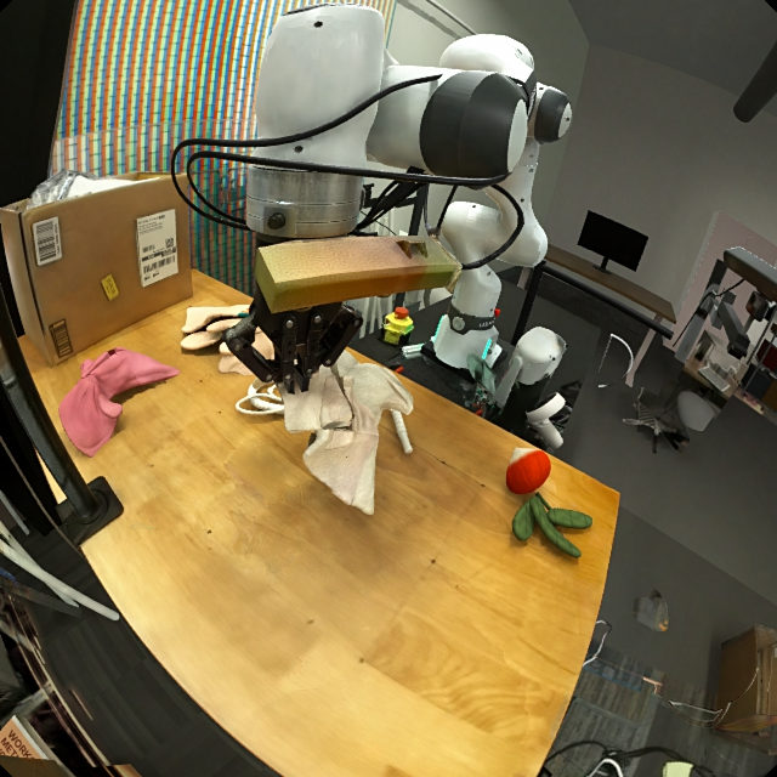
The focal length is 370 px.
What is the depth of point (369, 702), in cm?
26.6
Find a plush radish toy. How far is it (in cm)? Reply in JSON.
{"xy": [531, 512], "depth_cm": 46.6}
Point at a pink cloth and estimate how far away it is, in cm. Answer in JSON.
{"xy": [91, 430], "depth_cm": 41.7}
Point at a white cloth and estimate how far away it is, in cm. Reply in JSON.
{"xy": [349, 396], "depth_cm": 38.8}
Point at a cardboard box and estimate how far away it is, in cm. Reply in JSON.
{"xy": [105, 247], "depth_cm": 54.1}
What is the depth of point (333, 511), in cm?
44.3
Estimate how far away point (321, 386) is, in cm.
37.3
